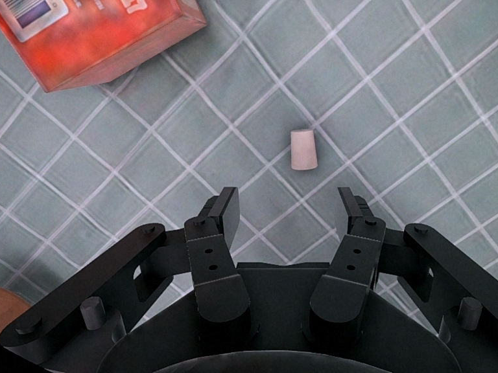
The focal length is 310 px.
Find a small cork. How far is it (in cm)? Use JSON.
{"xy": [303, 141], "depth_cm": 21.4}
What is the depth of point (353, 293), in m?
0.076
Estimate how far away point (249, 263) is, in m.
0.103
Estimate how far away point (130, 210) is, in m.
0.252
